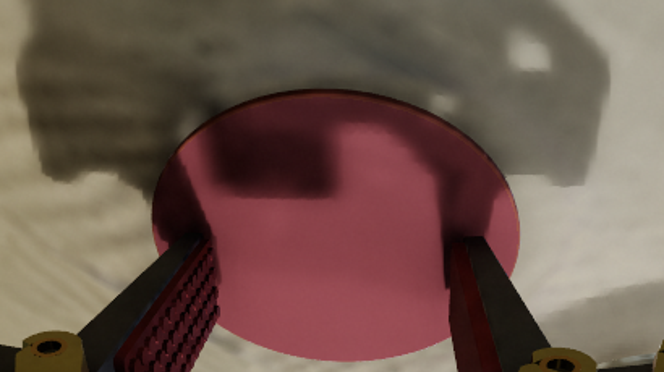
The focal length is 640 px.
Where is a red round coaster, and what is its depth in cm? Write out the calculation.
Pixel: (358, 233)
Edge pixels: (152, 225), (519, 225)
Size in pixels = 519 − 152 = 367 px
Physical size ≈ 8.7 cm
Distance from the camera = focal length × physical size ÷ size in pixels = 640 × 8.7 ÷ 367 = 15.2 cm
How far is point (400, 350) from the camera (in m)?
0.17
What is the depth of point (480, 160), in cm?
13.5
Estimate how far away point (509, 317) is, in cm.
10.6
